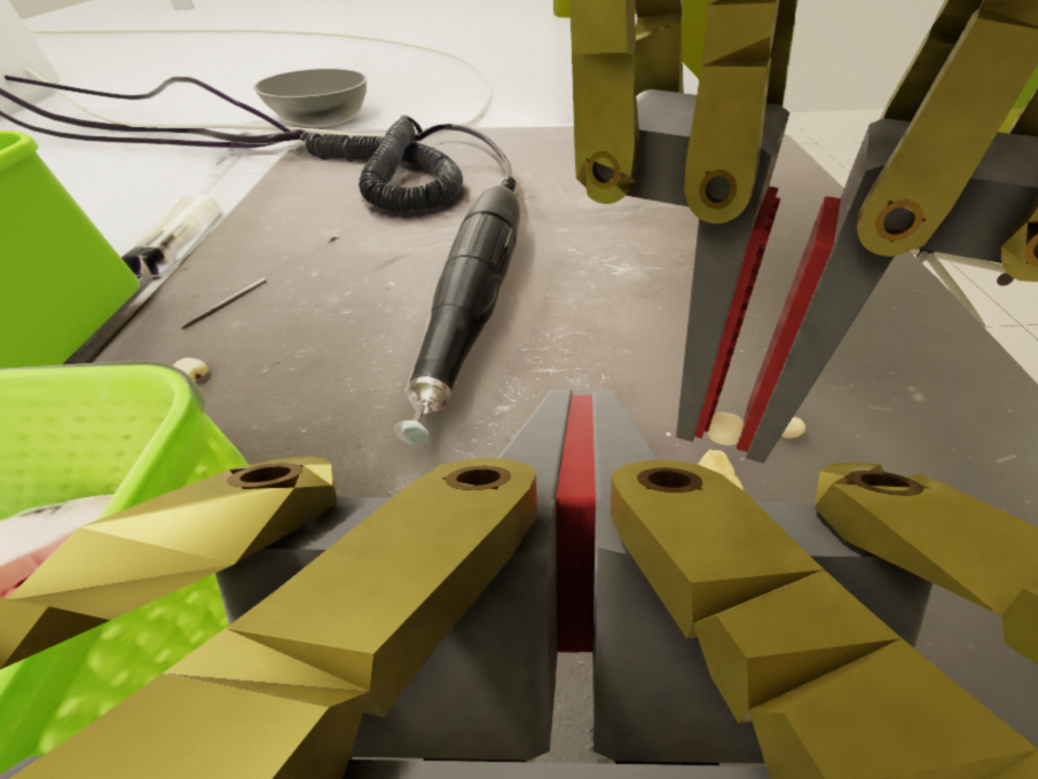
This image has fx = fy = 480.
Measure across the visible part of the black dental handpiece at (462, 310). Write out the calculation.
Real size ≈ 2.5 cm
Edge pixels: (430, 299), (488, 319)
Size in the image = √((488 - 430)² + (319 - 299)²) = 61 px
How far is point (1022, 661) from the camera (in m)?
0.129
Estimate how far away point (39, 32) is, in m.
0.654
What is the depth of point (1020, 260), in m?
0.070
